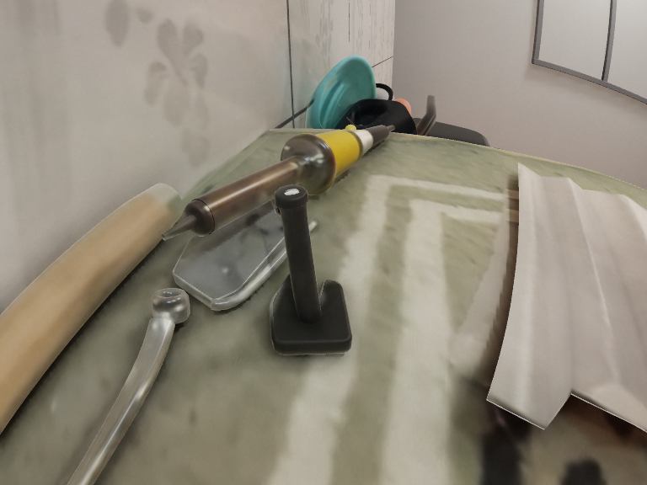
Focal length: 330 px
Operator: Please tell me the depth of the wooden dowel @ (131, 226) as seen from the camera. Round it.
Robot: around 4 inches
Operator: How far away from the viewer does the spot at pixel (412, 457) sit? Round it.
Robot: around 3 inches
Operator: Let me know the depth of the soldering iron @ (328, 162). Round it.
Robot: around 6 inches
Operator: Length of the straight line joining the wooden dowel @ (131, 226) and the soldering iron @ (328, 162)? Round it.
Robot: around 4 inches
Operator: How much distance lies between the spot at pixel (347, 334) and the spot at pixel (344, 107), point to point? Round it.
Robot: around 15 inches
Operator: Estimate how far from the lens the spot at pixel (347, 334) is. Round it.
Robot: around 4 inches
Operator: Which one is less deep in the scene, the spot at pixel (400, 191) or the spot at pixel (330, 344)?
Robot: the spot at pixel (330, 344)
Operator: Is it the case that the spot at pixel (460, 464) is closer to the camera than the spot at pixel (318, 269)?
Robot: yes
